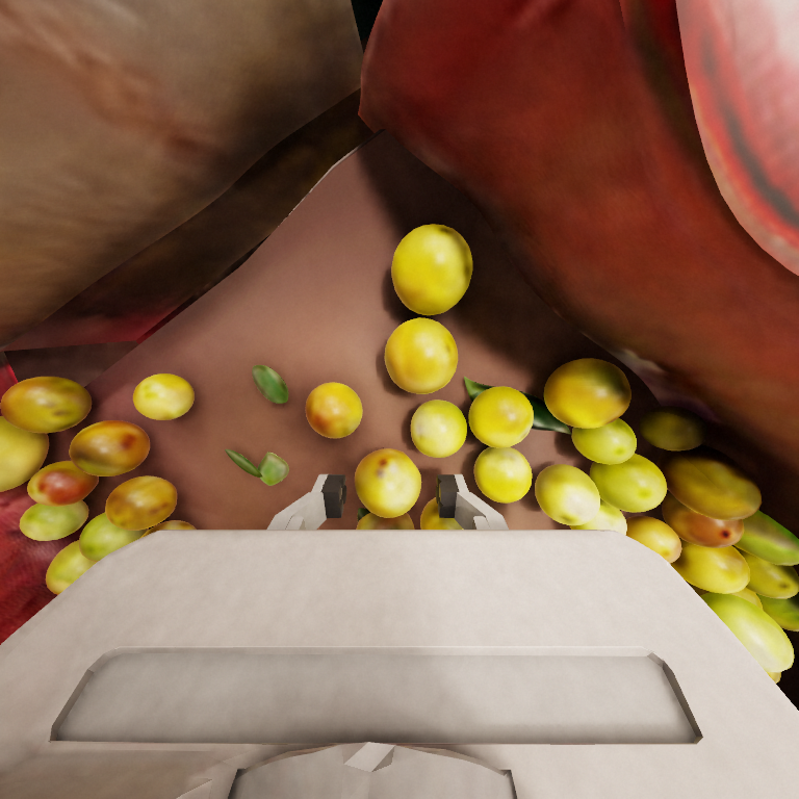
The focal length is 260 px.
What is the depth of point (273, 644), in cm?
6.8
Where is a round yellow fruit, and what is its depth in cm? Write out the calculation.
Position in the image: (382, 491)
Opposite edges: (364, 458), (411, 506)
Apparent span = sqrt((411 - 364)^2 + (506 - 458)^2) = 67 px
Real span ≈ 3.9 cm
Depth = focal length * real span / apparent span = 260 * 3.9 / 67 = 15.1 cm
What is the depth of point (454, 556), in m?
0.091
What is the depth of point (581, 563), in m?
0.089
